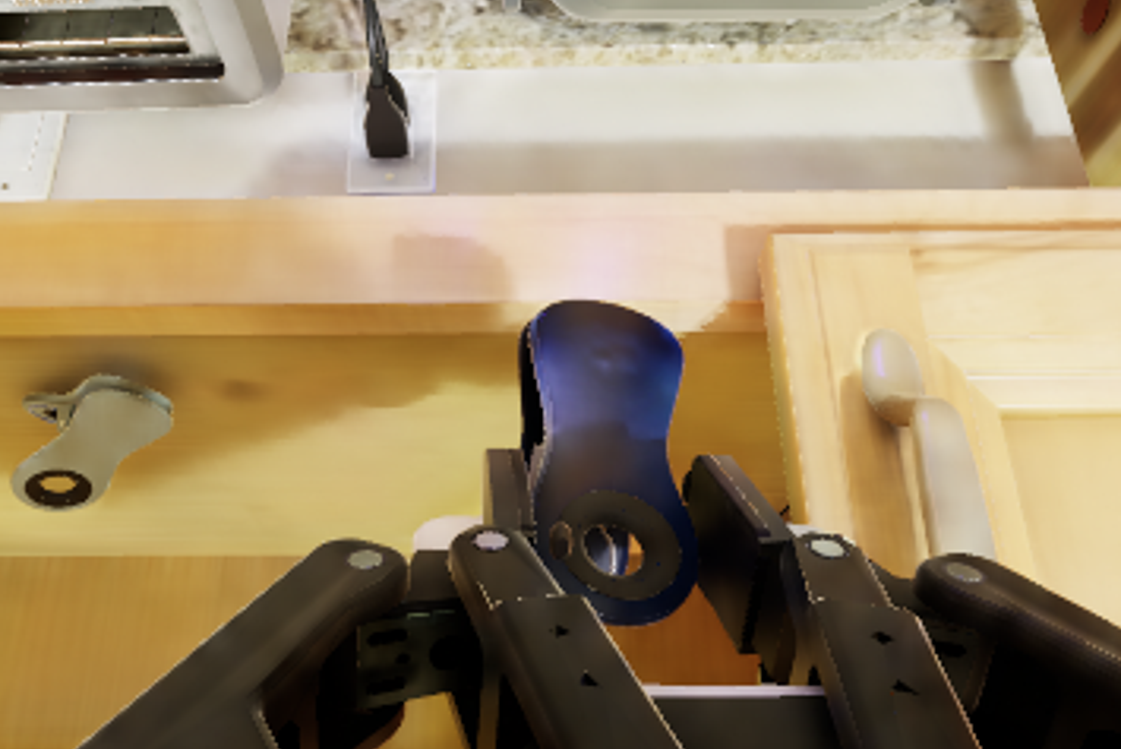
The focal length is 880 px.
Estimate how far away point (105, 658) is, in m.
0.534
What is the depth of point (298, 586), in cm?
11.2
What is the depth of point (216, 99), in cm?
61.4
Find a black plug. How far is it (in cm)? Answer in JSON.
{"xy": [383, 118], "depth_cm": 63.6}
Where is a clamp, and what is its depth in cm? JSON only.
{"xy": [89, 425], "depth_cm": 32.0}
